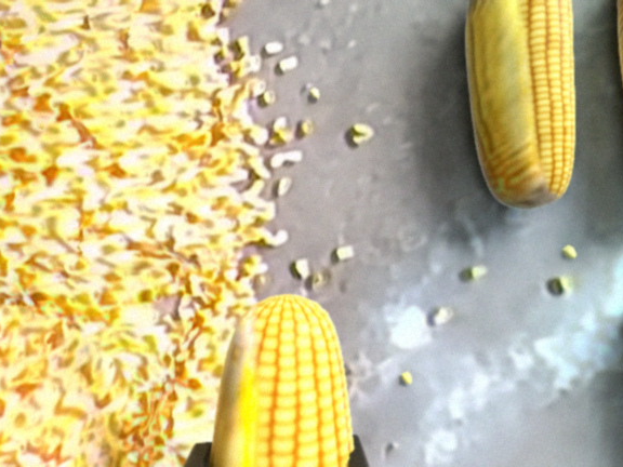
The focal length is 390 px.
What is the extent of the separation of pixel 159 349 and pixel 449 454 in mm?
234

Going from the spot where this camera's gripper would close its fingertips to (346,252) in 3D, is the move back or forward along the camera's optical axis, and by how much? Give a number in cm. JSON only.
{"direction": "forward", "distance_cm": 15.9}

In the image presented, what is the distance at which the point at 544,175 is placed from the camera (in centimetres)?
24.7

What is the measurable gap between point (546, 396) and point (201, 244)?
0.896ft

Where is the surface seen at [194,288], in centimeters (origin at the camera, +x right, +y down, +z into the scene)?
(-9.7, 4.5, 31.1)

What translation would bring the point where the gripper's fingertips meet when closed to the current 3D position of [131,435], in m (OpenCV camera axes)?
(-0.129, 0.073, 0.150)

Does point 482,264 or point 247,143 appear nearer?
point 482,264

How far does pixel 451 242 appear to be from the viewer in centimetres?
29.6

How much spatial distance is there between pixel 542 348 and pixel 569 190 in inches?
4.45

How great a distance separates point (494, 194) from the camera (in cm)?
27.2

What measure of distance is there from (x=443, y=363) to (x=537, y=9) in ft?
0.776

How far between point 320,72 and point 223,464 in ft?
0.917

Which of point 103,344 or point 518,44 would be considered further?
point 103,344

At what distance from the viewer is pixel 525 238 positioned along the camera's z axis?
11.44 inches

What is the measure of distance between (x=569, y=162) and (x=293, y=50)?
0.211 m

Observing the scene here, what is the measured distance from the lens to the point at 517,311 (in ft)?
0.946

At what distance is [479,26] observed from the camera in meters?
0.258

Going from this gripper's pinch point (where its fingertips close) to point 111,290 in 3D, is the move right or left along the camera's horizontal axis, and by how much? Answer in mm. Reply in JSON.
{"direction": "left", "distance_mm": 147}

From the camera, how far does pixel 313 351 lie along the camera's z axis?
123 millimetres

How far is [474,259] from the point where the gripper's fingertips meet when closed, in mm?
209

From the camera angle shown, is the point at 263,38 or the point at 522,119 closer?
the point at 522,119

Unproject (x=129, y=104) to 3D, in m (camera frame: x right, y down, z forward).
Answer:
(-0.146, -0.103, 0.299)

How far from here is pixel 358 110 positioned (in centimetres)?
30.7

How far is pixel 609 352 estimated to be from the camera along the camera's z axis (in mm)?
282

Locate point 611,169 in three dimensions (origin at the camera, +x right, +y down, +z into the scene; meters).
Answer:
(0.208, -0.045, 0.287)
